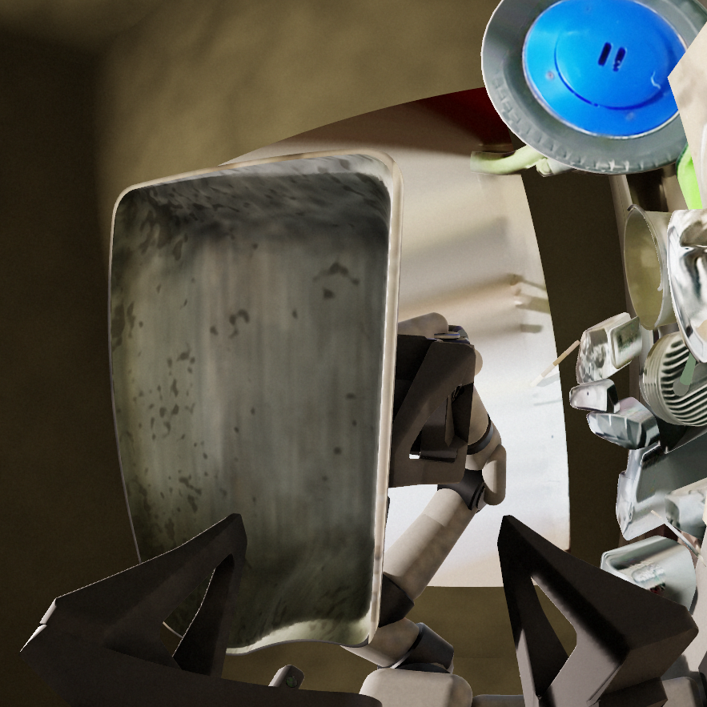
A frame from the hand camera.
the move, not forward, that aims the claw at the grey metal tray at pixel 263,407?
4.5 cm left, then 2.6 cm up
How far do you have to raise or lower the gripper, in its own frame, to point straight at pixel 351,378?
4.3 cm up
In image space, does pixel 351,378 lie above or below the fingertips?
Above
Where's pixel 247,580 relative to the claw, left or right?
Left
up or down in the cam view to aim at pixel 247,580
Down
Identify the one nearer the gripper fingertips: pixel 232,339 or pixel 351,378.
Pixel 351,378
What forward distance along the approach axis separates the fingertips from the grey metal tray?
4.3 cm
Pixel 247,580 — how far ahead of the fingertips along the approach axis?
2.0 cm
